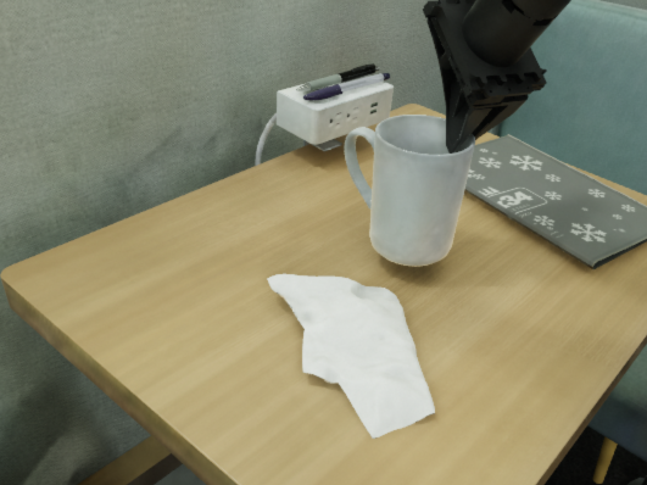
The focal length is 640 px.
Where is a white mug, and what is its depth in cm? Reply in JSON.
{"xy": [410, 194], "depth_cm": 56.5}
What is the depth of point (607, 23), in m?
1.226
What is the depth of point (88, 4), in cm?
64.7
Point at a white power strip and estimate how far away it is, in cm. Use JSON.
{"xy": [316, 123], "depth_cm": 74.8}
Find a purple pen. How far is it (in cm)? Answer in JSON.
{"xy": [323, 92], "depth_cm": 75.7}
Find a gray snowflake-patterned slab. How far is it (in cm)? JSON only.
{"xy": [526, 195], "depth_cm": 77.2}
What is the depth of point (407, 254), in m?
0.605
